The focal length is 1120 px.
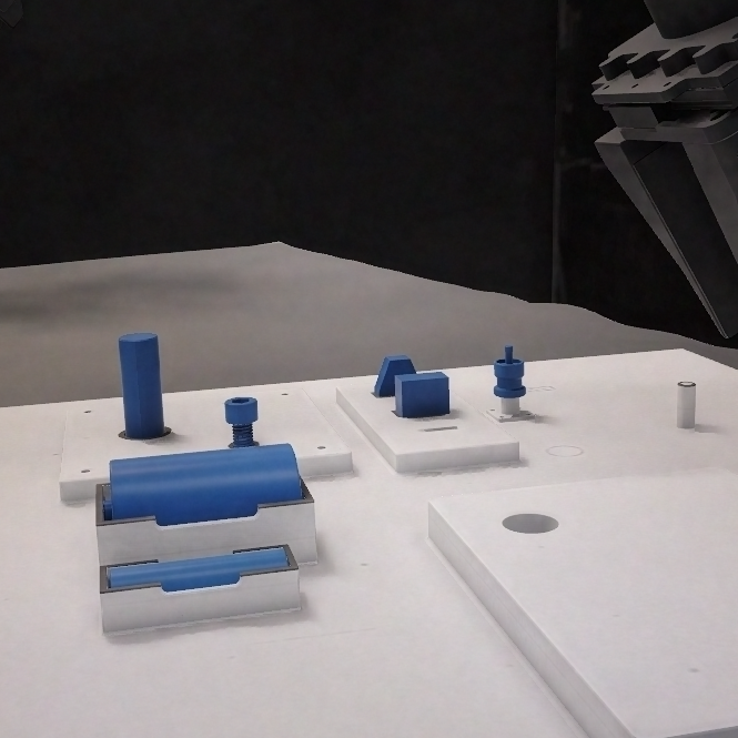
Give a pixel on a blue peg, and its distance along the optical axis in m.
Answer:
[132, 351], 0.454 m

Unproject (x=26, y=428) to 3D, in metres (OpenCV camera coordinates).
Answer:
(-0.158, 0.028, 0.515)

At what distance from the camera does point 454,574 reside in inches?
13.33

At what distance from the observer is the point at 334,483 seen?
0.425 meters

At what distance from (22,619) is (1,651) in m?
0.019

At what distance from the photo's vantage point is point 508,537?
1.083ft

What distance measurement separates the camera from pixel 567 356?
65.7cm

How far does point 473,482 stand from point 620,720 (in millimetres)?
193

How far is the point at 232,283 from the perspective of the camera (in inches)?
38.96

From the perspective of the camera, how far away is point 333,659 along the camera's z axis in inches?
11.38

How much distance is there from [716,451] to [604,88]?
0.164 meters

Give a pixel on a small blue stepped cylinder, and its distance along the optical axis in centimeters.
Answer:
(506,372), 49.8 centimeters

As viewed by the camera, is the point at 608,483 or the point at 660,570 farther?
the point at 608,483

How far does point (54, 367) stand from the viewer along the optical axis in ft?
2.211

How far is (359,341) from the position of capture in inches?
28.41

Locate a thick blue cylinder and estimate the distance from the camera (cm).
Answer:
(260, 482), 34.8 cm

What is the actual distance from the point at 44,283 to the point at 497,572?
0.808 meters

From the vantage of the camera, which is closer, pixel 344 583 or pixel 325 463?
pixel 344 583

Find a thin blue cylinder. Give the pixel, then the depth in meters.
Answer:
[213,576], 0.313 meters

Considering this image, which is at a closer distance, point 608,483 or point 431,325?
point 608,483

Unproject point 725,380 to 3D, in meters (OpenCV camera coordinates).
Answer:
(0.177, 0.005, 0.562)
